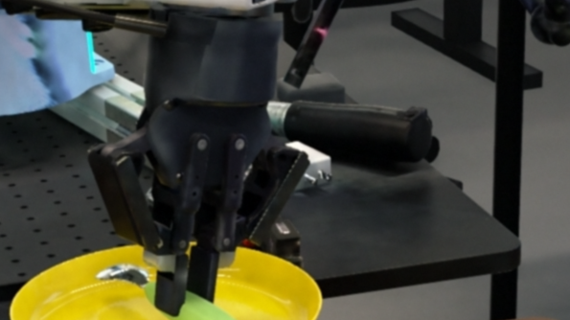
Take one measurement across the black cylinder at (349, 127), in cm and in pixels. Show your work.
Actual span ~ 3.8 cm
Opposite edges: (348, 153), (350, 104)
Apparent span = sqrt((350 - 348)**2 + (153 - 104)**2) = 49 px
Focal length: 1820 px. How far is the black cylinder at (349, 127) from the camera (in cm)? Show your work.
Depth = focal length * actual span / apparent span = 1820 * 3.8 / 49 = 141.1 cm
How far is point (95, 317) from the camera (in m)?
1.103
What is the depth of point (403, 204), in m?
1.346
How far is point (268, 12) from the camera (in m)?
0.999
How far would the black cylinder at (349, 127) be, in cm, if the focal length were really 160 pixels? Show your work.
Depth = focal length * actual span / apparent span = 160 * 3.8 / 49 = 12.4 cm
